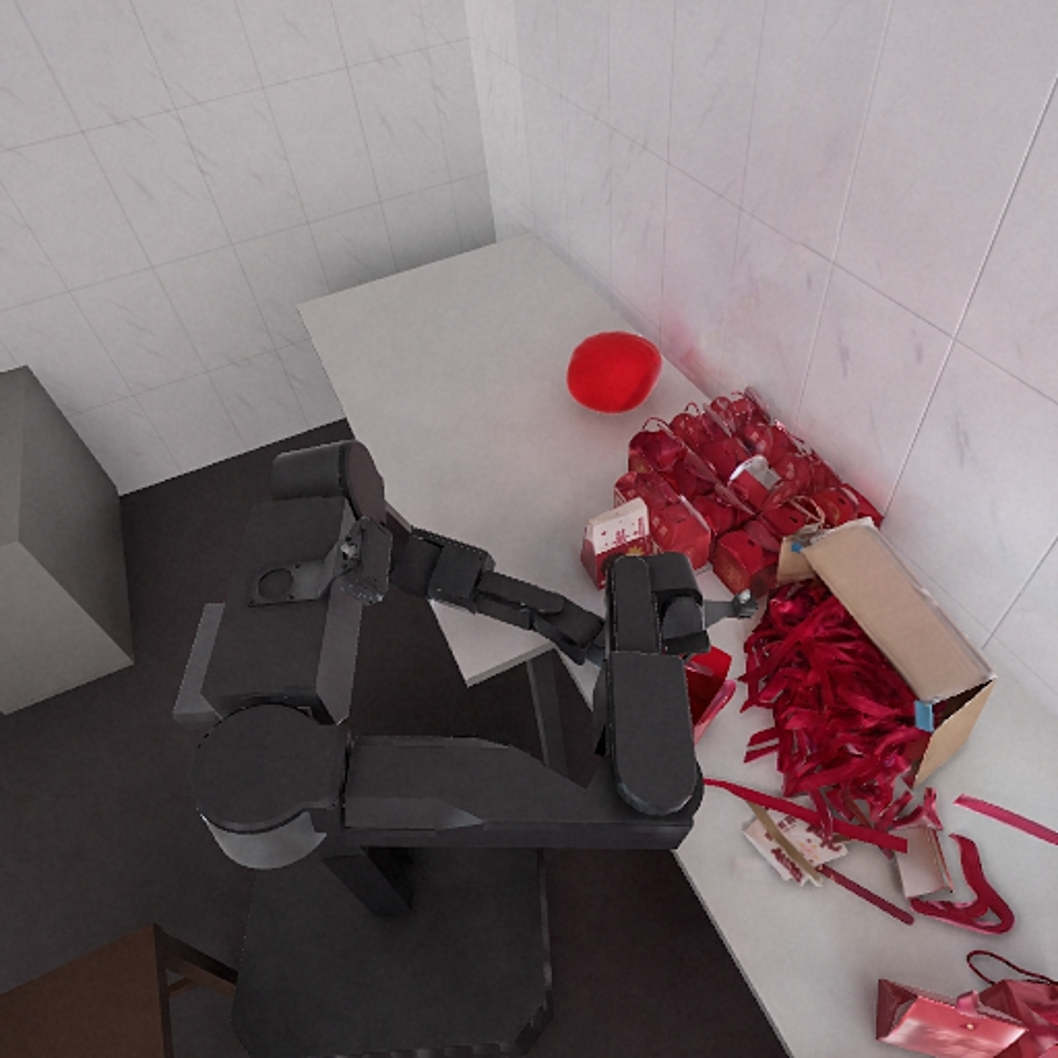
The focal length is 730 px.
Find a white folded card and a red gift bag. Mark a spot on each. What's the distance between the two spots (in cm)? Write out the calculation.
White folded card: pixel (924, 860), depth ≈ 98.7 cm
Red gift bag: pixel (945, 1019), depth ≈ 78.9 cm
Difference across the image ≈ 11.8 cm
Depth difference = 98.7 − 78.9 = 19.8 cm
Straight-line distance = √(difference across the image² + depth difference²) = √(11.8² + 19.8²) = 23.0 cm
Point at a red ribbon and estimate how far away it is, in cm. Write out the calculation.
Position in the image: (821, 780)
Opposite edges: (787, 796), (876, 754)
Apparent size = √((876 − 787)² + (796 − 754)²) = 98 px
True size ≈ 14.0 cm
Depth = focal length × true size ÷ apparent size = 730 × 14.0 ÷ 98 = 104.3 cm
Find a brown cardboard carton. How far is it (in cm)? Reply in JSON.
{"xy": [854, 548], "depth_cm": 110.2}
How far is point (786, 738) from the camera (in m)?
1.13
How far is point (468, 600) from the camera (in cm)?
122.6
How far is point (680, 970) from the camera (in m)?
1.58
